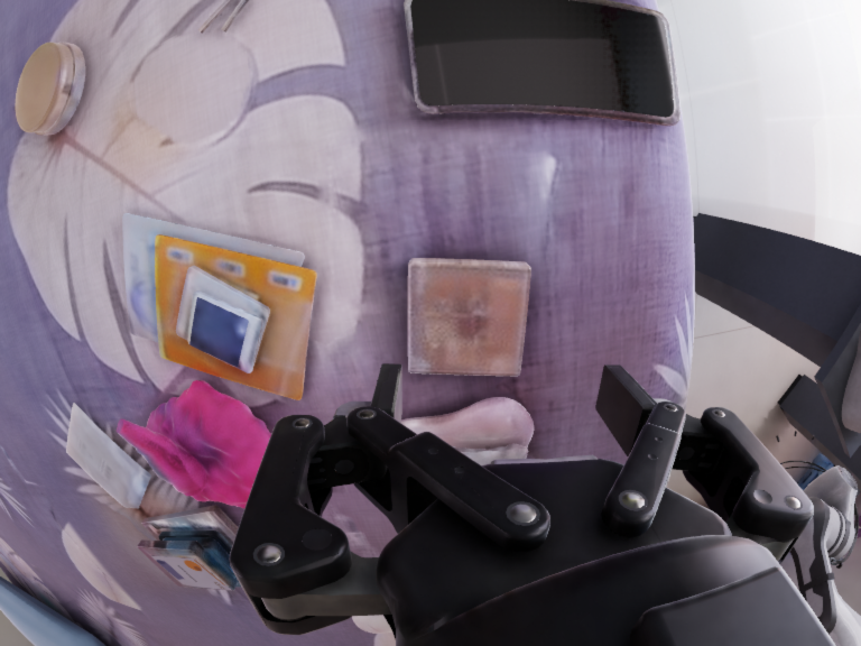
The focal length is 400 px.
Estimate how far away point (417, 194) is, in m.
0.216
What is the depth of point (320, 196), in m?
0.218
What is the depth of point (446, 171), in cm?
21.1
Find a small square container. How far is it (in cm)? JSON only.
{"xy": [453, 310], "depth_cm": 22.2}
